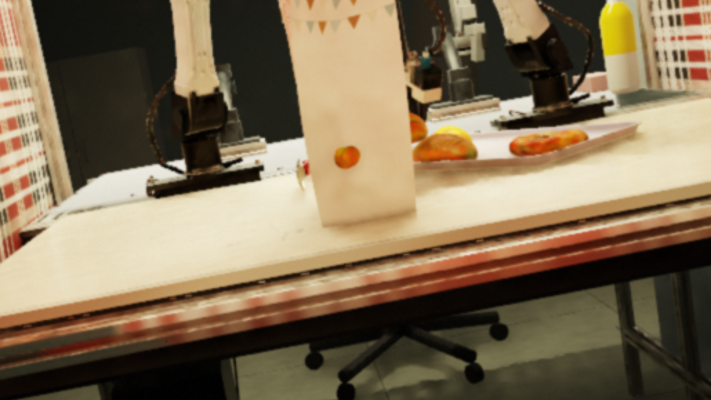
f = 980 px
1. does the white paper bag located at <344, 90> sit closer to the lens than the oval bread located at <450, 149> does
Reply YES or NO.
YES.
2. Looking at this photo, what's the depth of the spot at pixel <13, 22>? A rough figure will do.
184 centimetres.
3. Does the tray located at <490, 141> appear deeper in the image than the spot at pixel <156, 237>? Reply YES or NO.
YES.
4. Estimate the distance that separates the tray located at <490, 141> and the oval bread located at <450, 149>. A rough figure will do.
26 centimetres.
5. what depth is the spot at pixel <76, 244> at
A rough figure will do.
128 centimetres.
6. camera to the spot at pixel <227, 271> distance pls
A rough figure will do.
94 centimetres.
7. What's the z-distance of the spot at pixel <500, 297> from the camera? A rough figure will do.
98 centimetres.
